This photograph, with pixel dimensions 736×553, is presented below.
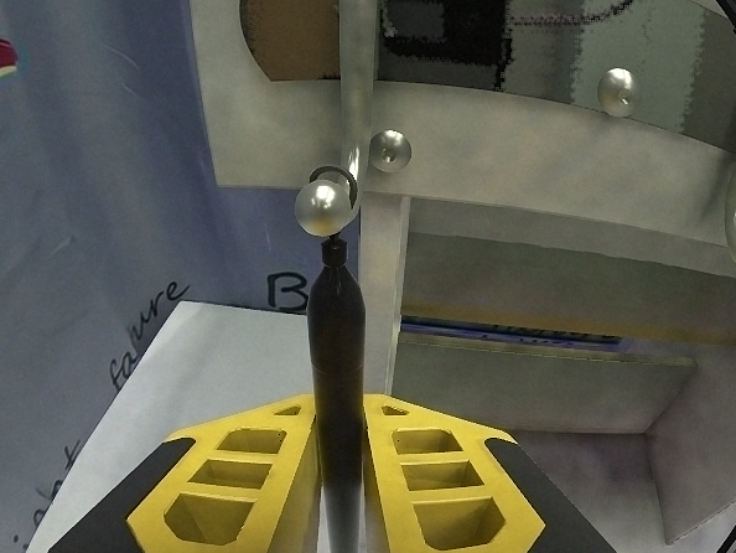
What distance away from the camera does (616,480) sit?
1.059ft

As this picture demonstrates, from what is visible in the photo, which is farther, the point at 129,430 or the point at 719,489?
the point at 129,430

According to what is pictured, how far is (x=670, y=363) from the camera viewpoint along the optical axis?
295 millimetres

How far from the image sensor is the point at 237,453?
58mm

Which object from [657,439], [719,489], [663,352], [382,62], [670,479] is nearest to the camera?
[382,62]

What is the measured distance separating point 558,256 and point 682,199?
17.3cm

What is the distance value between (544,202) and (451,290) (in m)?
0.19

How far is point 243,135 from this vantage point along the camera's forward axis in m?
0.07

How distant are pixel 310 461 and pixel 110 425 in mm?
425

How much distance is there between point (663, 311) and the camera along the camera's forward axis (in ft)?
0.78

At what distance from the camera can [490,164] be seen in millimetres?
71

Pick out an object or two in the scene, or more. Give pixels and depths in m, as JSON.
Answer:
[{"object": "plain black calligraphy brush", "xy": [346, 391], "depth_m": 0.067}]

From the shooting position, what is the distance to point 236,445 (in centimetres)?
6.9

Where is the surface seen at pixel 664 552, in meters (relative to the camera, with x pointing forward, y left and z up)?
(0.250, -0.300, -0.265)

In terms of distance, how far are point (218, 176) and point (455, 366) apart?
0.951 ft

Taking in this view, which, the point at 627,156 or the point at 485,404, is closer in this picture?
the point at 627,156

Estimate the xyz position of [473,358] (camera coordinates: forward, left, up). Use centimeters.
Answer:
(32.2, -8.9, -6.8)

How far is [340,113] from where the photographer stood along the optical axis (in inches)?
2.72
